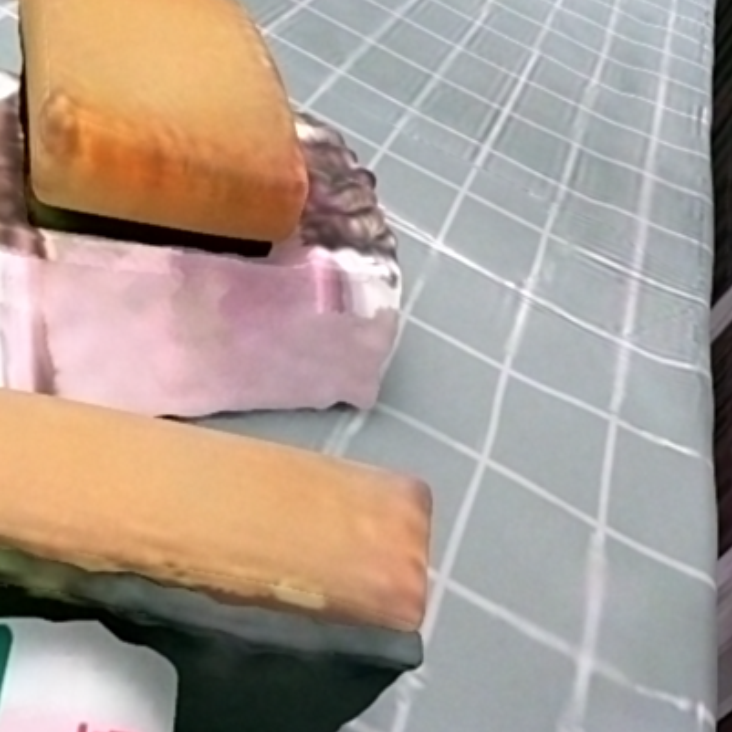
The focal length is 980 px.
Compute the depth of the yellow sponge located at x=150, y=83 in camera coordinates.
Roughly 24.5cm.
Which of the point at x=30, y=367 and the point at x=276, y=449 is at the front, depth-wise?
The point at x=276, y=449.
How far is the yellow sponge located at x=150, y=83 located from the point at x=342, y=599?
Roughly 14.8cm.
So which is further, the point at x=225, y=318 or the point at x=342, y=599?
The point at x=225, y=318.
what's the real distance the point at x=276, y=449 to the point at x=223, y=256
Roughly 10.6cm.
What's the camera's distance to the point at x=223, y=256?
Roughly 26.4cm.
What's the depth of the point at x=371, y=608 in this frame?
Roughly 16.2cm.
